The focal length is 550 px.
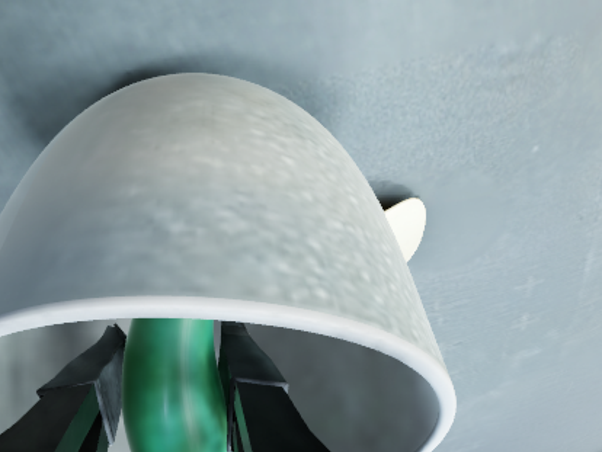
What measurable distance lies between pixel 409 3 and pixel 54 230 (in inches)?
5.07

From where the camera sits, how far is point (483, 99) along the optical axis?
0.194m

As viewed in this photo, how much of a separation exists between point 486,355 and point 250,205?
0.926 feet

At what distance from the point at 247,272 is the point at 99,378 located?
0.061 metres

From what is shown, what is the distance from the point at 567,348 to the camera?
34.9 cm

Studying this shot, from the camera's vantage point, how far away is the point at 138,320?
130 mm

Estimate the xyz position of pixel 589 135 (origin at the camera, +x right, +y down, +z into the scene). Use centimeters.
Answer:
(12.5, -3.5, 21.4)

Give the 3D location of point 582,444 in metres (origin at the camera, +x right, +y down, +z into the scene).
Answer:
(0.319, 0.249, 0.536)

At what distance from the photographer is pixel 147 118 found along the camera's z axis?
0.117 metres

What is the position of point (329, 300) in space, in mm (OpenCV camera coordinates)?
(5, 12, 88)

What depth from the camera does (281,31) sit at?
166 mm

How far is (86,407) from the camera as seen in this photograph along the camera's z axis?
0.114m

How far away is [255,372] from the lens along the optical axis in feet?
0.416

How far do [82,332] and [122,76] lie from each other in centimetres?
9.0

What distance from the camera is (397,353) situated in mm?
93

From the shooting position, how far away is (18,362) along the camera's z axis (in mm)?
147

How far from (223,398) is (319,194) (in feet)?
0.216
